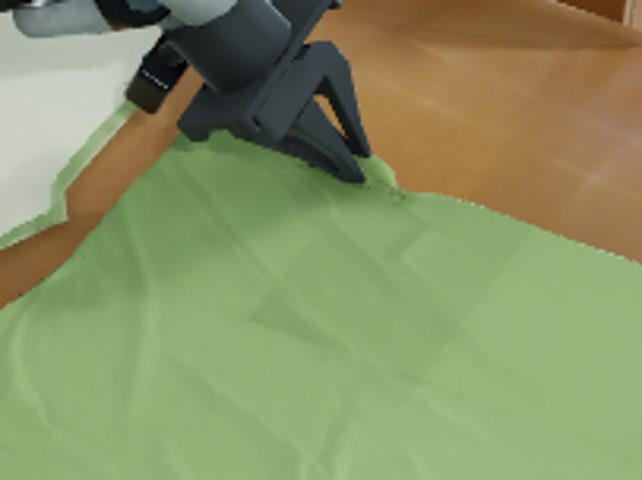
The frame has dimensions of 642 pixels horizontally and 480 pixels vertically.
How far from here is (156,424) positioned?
9.867 feet

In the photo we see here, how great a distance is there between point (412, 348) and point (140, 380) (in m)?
0.15

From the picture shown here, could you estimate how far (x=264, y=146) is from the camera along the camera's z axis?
10.329 ft

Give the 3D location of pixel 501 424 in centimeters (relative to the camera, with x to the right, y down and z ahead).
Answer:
(9.8, 10.0, 300.1)

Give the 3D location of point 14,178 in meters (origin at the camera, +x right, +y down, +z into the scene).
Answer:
(-0.178, -0.036, 3.198)

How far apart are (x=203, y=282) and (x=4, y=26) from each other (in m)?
0.29

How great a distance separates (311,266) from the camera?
10.198 feet

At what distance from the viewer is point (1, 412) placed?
3.01 m

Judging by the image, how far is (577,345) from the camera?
3035 millimetres

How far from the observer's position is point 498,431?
2997 mm

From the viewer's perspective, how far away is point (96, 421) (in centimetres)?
300.6

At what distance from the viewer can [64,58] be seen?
3299mm

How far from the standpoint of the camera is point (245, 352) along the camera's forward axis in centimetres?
305.8

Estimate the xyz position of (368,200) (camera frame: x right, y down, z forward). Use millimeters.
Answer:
(27, -22, 3145)
